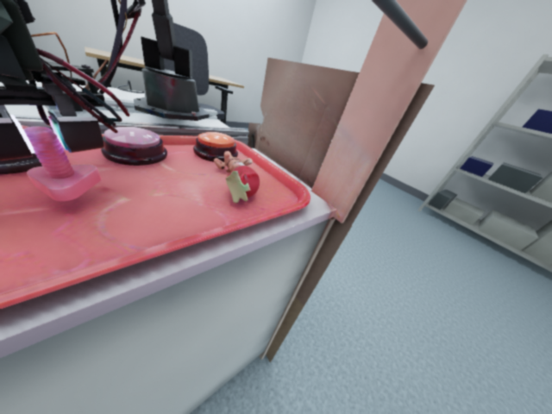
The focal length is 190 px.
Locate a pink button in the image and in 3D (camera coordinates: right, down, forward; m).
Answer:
[141,151], at (-0.203, -0.084, 0.281)

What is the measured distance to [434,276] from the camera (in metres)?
1.349

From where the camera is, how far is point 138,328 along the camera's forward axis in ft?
0.611

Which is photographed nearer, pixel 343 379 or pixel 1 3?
pixel 1 3

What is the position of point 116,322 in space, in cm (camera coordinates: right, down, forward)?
(-14.1, 10.2, 16.4)

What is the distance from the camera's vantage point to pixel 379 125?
24.7 cm

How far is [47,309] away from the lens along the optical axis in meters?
0.127

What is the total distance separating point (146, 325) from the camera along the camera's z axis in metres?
0.191

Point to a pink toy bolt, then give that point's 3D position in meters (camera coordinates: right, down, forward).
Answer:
[66, 175], at (-0.202, -0.030, 0.179)

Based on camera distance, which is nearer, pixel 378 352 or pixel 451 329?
pixel 378 352

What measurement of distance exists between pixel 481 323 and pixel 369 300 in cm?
71.2

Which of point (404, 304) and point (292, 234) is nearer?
point (292, 234)

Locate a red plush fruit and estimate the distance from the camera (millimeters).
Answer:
[247,183], 247 millimeters

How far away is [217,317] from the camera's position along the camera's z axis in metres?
0.284

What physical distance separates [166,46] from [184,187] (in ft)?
1.016

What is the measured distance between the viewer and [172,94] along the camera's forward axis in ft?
1.254

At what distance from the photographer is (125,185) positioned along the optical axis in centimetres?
24.3

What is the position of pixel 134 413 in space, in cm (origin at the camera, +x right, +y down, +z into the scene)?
(-22.7, 33.1, 29.7)

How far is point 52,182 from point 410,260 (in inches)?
71.82

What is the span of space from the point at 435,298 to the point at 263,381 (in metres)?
1.172
